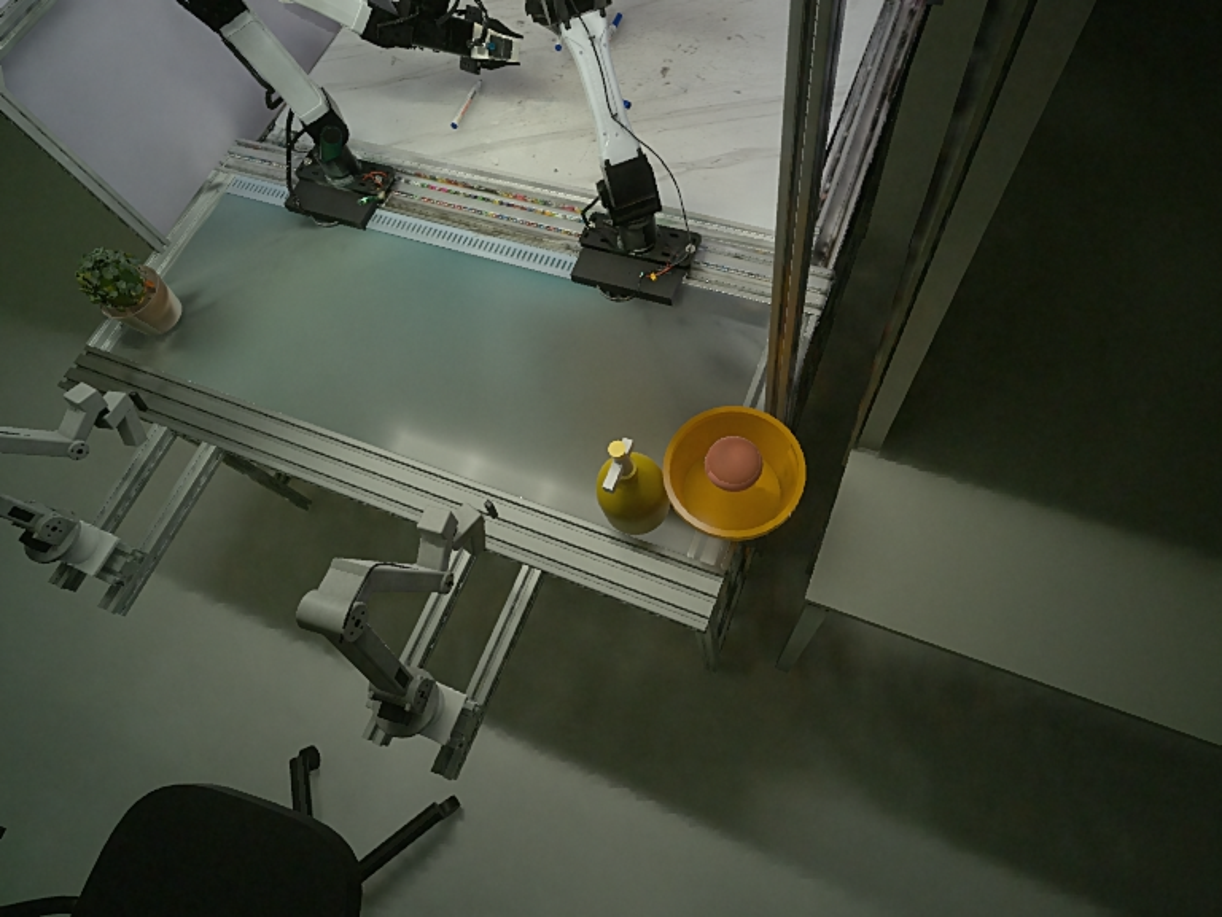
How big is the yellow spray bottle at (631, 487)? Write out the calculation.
Actual size: about 9.6 cm
Edges: (604, 514), (655, 464)
Size in pixels = sqrt((655 - 604)^2 + (514 - 464)^2) = 71 px
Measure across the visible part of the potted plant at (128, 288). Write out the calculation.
Actual size: about 11.2 cm
Edges: (105, 315), (149, 265)
Size in pixels = sqrt((149 - 105)^2 + (315 - 265)^2) = 67 px
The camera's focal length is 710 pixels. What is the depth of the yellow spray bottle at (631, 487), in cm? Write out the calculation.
Distance from the camera = focal length * actual size / size in pixels = 710 * 9.6 / 71 = 96.0 cm
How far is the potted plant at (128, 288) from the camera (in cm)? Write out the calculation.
Distance from the camera = focal length * actual size / size in pixels = 710 * 11.2 / 67 = 118.7 cm
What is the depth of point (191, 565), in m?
1.967
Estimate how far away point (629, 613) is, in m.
1.734
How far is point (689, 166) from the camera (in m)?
1.264
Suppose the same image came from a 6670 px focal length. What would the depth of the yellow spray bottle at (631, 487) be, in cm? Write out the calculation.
Distance from the camera = focal length * actual size / size in pixels = 6670 * 9.6 / 71 = 901.9 cm
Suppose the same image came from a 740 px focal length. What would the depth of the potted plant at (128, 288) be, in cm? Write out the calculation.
Distance from the camera = focal length * actual size / size in pixels = 740 * 11.2 / 67 = 123.7 cm
